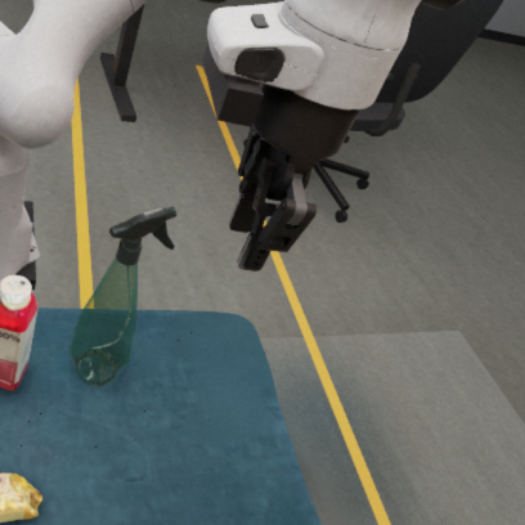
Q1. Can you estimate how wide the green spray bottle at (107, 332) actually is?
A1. approximately 0.081 metres

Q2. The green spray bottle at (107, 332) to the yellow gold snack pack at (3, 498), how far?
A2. approximately 0.239 metres

